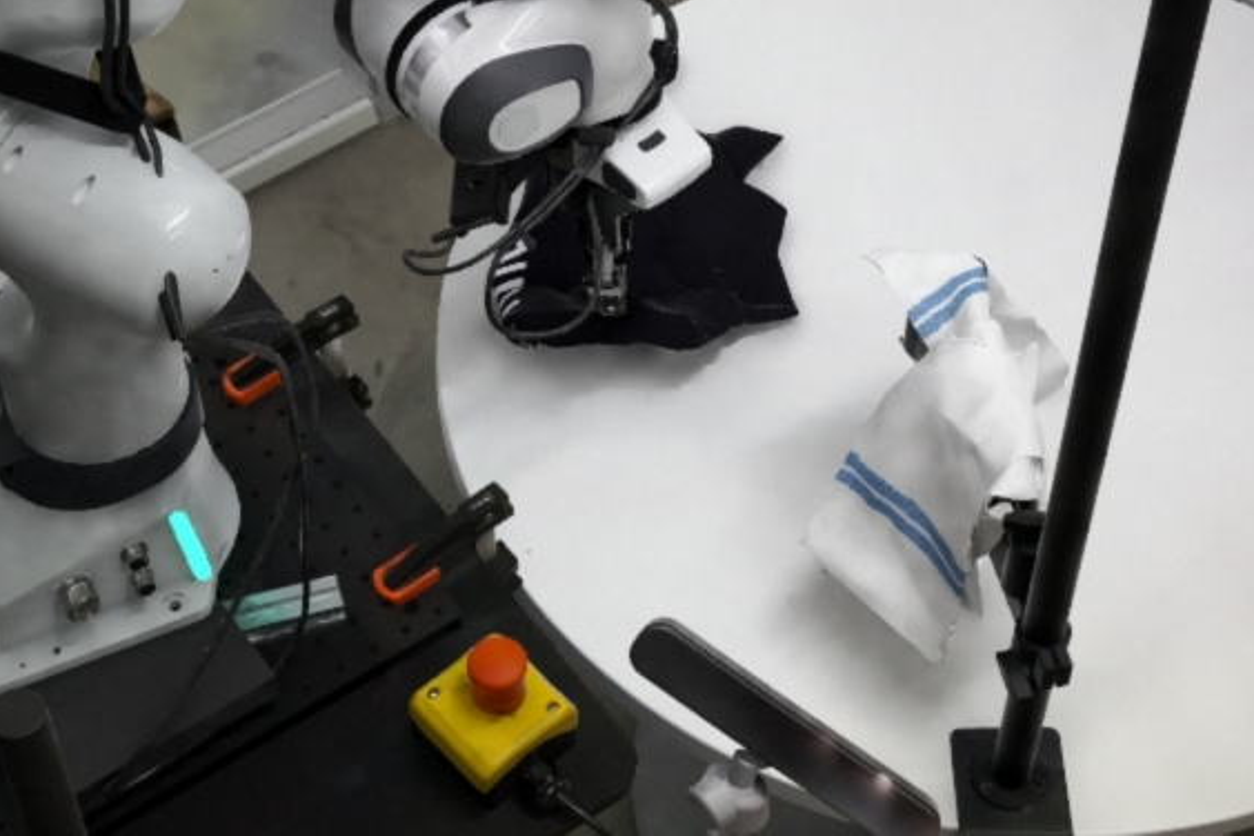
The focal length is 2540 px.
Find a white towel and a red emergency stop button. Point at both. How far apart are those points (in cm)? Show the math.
White towel: at (981, 365), depth ~ 166.1 cm
Red emergency stop button: at (505, 683), depth ~ 154.6 cm
Offset across the image ~ 35.8 cm
Depth offset = 166.1 - 154.6 = 11.5 cm
Distance = sqrt(offset across the image**2 + depth offset**2) = sqrt(35.8**2 + 11.5**2) = 37.6 cm
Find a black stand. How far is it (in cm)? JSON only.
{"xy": [1161, 38], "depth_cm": 120.0}
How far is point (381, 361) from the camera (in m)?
2.881
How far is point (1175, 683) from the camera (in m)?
1.807
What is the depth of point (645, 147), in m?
1.718
